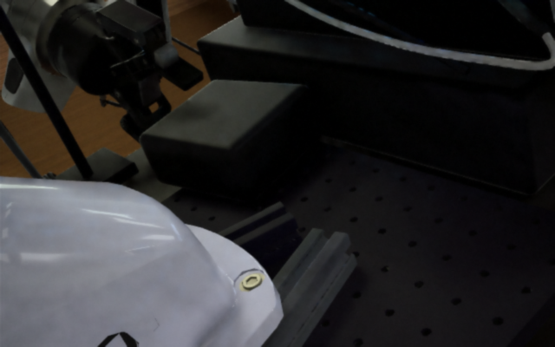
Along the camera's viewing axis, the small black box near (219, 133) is 48.8cm out.
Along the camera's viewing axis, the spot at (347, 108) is 51.6cm out.
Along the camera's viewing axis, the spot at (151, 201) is 31.8cm out.
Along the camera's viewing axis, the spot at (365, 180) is 47.1cm out.
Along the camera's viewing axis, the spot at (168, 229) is 29.5cm out.
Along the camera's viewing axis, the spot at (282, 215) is 43.1cm out.
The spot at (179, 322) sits 29.7cm from the camera.
